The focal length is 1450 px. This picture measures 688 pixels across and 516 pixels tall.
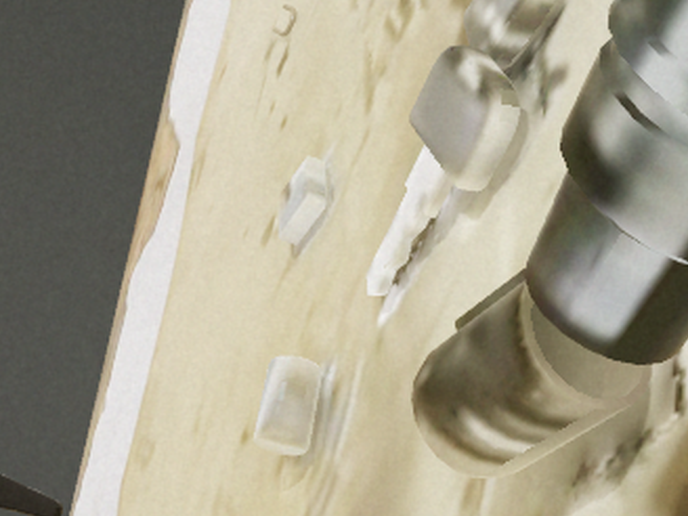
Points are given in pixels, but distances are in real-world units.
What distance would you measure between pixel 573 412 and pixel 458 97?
67 mm

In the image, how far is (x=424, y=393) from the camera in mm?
165

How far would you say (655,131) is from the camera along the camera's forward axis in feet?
0.346

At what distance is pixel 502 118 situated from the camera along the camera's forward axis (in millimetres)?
198

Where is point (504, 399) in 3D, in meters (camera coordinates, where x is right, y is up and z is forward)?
(0.017, -0.015, 0.154)

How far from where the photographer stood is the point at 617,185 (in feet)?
0.357

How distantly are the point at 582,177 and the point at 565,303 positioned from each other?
0.039 feet

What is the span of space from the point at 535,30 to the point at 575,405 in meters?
0.073

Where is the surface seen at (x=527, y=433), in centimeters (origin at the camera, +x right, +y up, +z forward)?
(2.0, -1.9, 15.6)

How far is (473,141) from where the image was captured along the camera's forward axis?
20.1 centimetres

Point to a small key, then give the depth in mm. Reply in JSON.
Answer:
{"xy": [470, 116], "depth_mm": 202}

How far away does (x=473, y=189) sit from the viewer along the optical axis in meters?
0.205

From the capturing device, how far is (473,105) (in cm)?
20.2

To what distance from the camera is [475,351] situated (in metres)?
0.157
